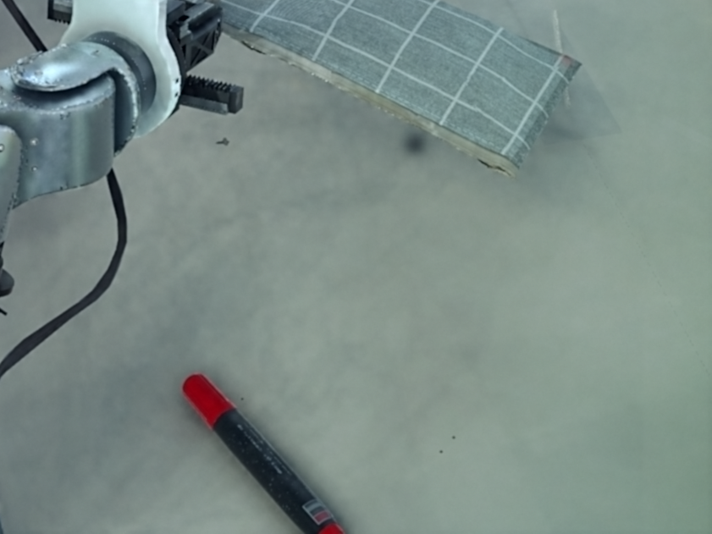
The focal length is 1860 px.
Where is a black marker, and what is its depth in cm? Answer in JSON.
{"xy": [229, 427], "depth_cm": 100.9}
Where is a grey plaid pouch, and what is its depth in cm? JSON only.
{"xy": [345, 46], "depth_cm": 104.8}
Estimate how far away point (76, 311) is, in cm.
86.3
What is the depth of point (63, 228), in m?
1.128
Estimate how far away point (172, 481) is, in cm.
101.1
